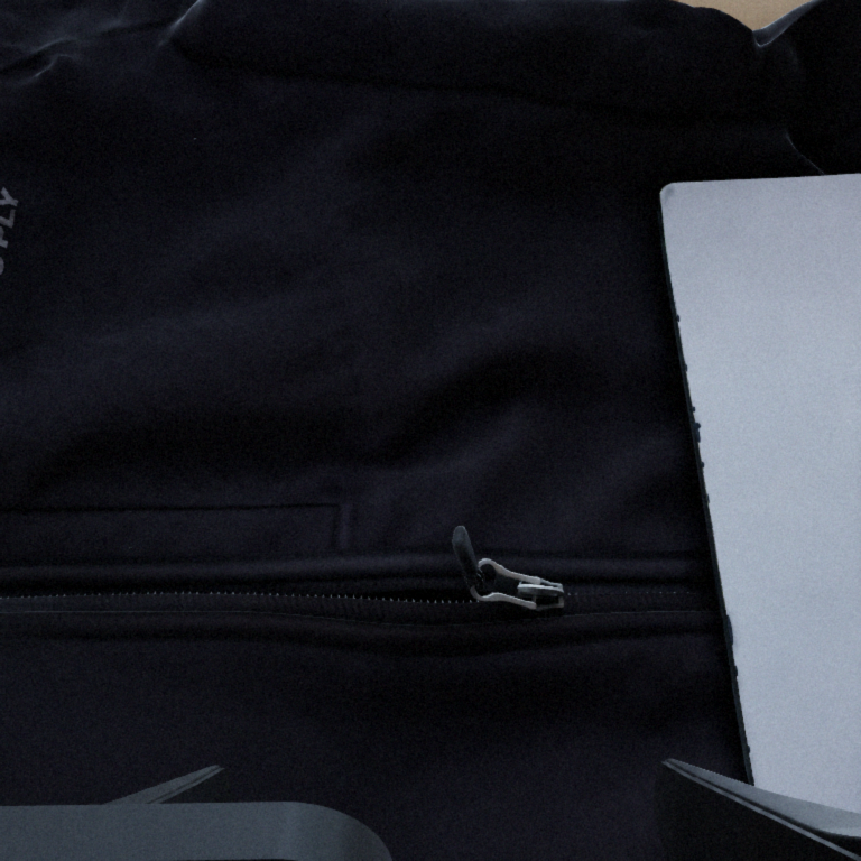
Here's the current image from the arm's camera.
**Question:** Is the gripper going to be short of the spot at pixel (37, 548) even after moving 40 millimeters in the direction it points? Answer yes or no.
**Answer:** yes

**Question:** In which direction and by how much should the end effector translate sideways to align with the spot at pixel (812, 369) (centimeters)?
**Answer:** Taken left-right from the claw, the spot at pixel (812, 369) is located 11.3 centimeters to the right.

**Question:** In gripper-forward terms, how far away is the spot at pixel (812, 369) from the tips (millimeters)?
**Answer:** The forward distance from the fingertips along the gripper's axis to the spot at pixel (812, 369) is 141 millimeters.

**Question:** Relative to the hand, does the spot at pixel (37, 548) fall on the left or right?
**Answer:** Relative to the gripper, the spot at pixel (37, 548) is on the left.

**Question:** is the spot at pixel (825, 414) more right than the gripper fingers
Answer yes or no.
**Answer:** yes

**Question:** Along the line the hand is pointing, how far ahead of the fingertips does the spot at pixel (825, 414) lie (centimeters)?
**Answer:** The forward offset of the spot at pixel (825, 414) from the gripper's fingertips along the approach axis is 13.0 centimeters.

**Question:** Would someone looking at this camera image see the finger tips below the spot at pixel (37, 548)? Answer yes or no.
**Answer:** Yes.

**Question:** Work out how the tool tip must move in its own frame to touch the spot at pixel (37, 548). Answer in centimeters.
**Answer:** Measured from the fingertips in the end effector's frame, the spot at pixel (37, 548) lies 11.6 centimeters to the left, 2.6 centimeters down and 10.4 centimeters forward.

